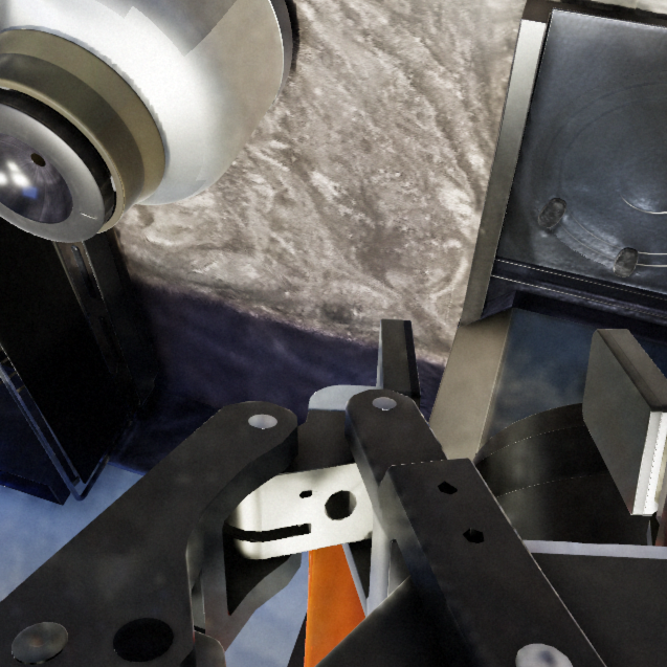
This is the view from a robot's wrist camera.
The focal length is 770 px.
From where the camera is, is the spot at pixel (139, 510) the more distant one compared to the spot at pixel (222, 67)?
No.
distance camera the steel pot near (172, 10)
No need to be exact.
About 39 centimeters.
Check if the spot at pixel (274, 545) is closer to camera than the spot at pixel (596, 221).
Yes.
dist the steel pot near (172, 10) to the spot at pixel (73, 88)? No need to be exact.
About 6 centimeters.
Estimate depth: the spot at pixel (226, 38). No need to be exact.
About 41 centimeters.
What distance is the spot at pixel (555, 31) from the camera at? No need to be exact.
About 41 centimeters.
